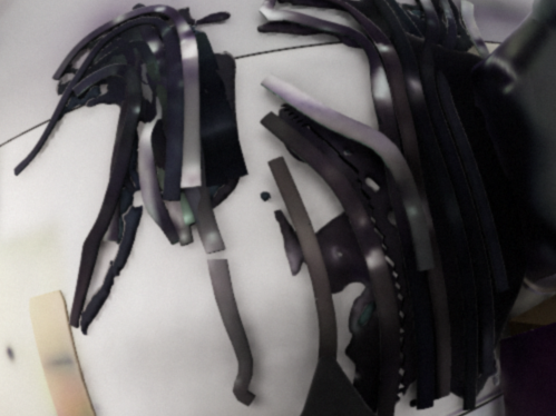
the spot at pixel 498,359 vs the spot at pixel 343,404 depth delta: 3.8 cm
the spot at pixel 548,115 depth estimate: 7.8 cm
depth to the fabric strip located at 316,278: 10.4 cm
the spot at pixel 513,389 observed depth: 8.9 cm
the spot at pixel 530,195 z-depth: 9.6 cm
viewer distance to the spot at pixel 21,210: 12.0 cm
